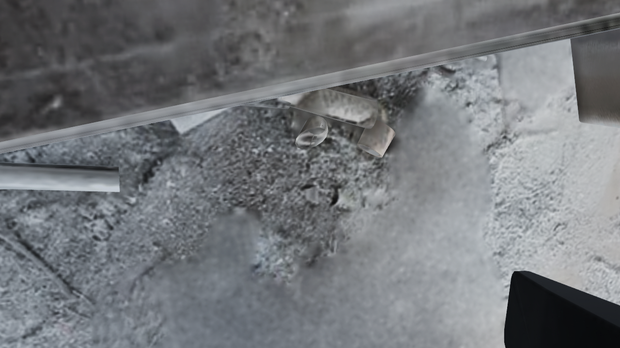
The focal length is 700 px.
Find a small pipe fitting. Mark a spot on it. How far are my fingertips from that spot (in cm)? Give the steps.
Where the fingertips would meet: pixel (249, 311), depth ≈ 12.1 cm
Small pipe fitting: pixel (375, 142), depth ≈ 96.1 cm
Forward = object depth - fingertip depth = 96.1 - 12.1 = 84.0 cm
Right of the fingertips ≈ 10.0 cm
Down from the fingertips ≈ -6.6 cm
Total distance = √(forward² + right² + down²) = √(84.0² + 10.0² + (-6.6)²) = 84.9 cm
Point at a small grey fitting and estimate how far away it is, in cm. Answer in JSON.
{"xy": [303, 137], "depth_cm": 91.9}
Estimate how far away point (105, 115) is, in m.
0.237
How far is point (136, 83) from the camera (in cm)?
23.7
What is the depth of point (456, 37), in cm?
25.5
